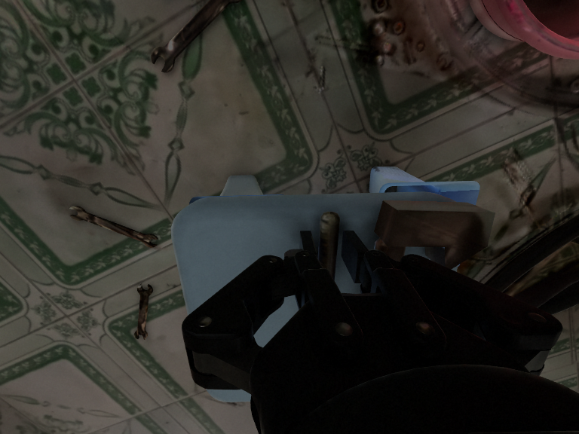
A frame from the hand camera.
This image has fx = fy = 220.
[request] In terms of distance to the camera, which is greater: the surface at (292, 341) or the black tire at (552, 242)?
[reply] The black tire at (552, 242)
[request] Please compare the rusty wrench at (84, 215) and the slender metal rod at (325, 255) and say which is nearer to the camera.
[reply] The slender metal rod
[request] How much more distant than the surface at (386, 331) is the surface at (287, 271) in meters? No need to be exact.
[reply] 0.04 m
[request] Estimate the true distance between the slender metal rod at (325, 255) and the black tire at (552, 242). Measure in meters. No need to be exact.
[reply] 0.41 m
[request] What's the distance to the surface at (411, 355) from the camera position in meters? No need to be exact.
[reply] 0.07 m
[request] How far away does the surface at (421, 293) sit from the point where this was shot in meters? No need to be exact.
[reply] 0.13 m
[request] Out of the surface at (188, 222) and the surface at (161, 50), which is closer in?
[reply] The surface at (188, 222)
